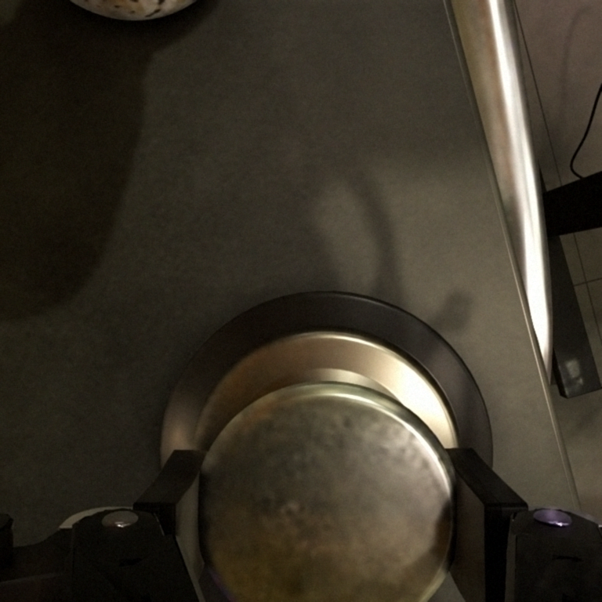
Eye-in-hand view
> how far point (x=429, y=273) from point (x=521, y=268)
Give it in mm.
98 mm
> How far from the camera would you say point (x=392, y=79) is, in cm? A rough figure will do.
17 cm
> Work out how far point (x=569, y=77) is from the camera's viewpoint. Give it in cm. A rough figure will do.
103 cm
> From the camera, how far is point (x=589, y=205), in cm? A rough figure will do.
74 cm
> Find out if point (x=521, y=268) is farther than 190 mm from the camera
Yes
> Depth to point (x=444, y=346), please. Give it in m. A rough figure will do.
0.14 m
